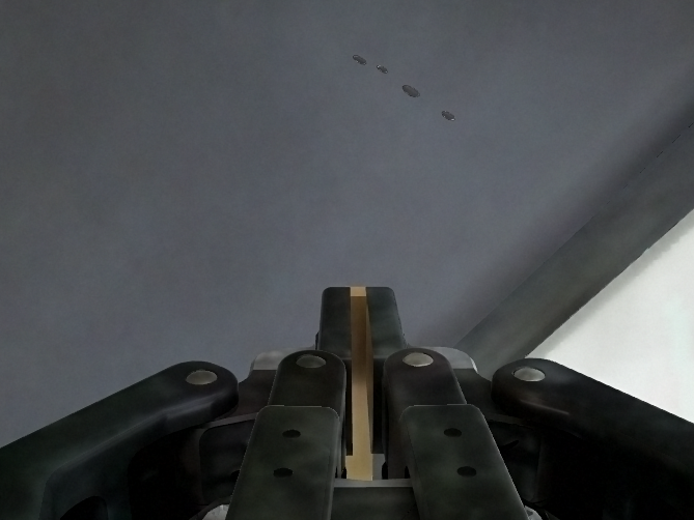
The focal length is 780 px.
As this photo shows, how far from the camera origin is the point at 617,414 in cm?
11.8

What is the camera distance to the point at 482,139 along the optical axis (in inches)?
10.57

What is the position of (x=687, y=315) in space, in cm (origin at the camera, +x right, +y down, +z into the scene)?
(12.8, 2.1, 29.6)

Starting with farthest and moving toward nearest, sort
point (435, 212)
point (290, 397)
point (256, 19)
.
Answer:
point (435, 212)
point (256, 19)
point (290, 397)

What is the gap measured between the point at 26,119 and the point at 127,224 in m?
0.048

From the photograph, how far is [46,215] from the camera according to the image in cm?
27.6

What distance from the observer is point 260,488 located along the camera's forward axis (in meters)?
0.095

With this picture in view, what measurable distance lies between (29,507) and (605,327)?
0.243m

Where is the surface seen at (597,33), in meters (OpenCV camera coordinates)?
(0.081, -0.074, 0.257)

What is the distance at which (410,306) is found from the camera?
0.290 metres

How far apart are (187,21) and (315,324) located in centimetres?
11.6

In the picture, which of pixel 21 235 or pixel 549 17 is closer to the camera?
pixel 549 17

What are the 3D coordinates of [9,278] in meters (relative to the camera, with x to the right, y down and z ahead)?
(-0.123, 0.007, 0.284)

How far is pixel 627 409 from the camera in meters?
0.120

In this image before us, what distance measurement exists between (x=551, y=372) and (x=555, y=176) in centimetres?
15.5

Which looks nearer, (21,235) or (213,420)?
(213,420)

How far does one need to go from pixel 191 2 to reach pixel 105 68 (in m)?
0.036

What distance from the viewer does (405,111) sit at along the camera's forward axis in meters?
0.265

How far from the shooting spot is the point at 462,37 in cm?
25.7

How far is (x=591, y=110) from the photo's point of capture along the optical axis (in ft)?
0.871

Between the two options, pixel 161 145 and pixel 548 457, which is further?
pixel 161 145

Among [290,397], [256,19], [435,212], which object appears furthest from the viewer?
[435,212]

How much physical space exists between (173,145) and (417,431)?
0.186 metres
